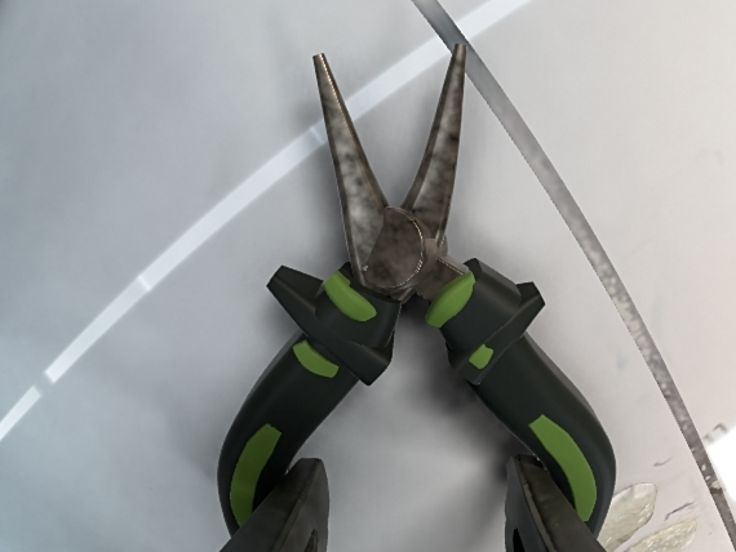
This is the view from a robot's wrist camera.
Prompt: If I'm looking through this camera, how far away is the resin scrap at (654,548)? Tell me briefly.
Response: Estimated at 106 millimetres.

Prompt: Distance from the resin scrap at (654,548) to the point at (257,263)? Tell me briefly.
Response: Somewhere around 134 millimetres.

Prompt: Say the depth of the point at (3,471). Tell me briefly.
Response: That's 132 millimetres.

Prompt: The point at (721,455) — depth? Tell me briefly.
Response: It's about 95 millimetres away.

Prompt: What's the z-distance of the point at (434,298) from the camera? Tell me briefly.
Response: About 74 millimetres from the camera.

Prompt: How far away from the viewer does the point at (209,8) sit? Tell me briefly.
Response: About 74 millimetres.

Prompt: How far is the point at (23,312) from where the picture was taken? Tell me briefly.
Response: Depth: 103 millimetres.

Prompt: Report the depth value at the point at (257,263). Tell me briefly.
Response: About 90 millimetres from the camera.

